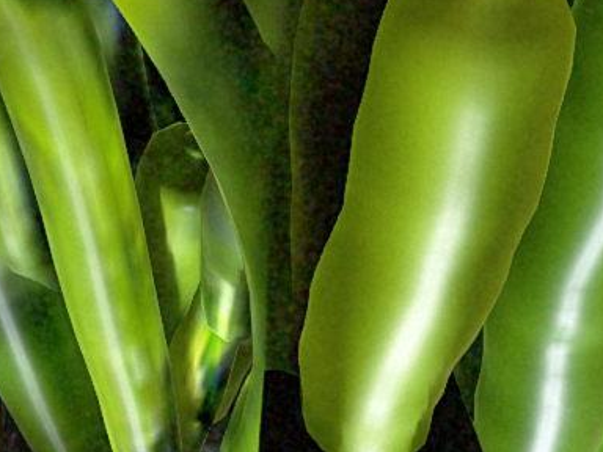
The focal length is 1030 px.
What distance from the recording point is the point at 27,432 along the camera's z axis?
0.167 m

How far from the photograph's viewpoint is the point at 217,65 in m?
0.086

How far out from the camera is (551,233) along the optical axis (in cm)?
8.9

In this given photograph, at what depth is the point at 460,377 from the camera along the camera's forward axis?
13.1 centimetres

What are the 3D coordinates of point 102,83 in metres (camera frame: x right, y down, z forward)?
(-0.020, -0.014, 0.101)

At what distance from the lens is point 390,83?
0.217 ft

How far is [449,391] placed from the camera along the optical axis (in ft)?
0.347

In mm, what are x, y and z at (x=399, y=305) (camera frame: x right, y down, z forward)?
(7, 6, 78)

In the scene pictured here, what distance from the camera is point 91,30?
0.318 ft

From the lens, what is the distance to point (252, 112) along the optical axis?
0.292 ft

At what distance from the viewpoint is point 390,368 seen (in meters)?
0.083
